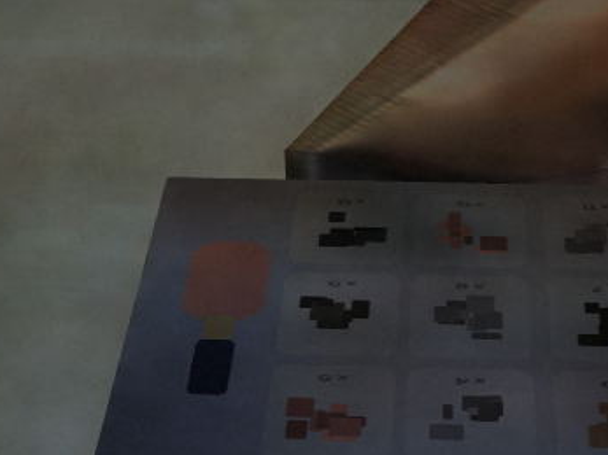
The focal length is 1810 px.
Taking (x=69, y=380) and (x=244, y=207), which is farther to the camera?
(x=69, y=380)

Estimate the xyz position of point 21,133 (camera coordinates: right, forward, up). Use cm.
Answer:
(-10.4, 67.3, 3.5)

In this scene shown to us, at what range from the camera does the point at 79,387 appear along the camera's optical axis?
0.548 meters

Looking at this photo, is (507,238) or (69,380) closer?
(507,238)

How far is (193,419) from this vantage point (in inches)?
17.28

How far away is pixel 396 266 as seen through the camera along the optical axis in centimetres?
48.9

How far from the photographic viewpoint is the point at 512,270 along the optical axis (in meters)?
0.486

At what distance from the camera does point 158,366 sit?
456 mm

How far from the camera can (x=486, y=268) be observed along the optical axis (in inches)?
19.19

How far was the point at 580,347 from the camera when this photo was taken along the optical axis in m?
0.458

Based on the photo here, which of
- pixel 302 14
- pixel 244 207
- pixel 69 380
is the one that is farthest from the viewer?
pixel 302 14

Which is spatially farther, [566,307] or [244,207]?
[244,207]

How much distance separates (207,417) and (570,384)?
0.293 feet

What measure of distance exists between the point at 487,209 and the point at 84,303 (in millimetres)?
145

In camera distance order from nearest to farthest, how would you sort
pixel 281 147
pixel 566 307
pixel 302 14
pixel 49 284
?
pixel 566 307
pixel 49 284
pixel 281 147
pixel 302 14

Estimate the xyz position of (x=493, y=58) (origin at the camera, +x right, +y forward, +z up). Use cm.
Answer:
(6.3, 59.8, 5.6)

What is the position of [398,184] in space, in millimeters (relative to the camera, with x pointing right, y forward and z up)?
(27, 523, 12)

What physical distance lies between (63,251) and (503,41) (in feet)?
0.536

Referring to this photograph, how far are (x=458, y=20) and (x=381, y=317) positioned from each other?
18.1 cm

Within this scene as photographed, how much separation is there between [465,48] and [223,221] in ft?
0.442

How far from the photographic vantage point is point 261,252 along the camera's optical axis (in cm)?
49.6

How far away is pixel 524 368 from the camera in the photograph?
0.451m

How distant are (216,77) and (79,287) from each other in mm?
144
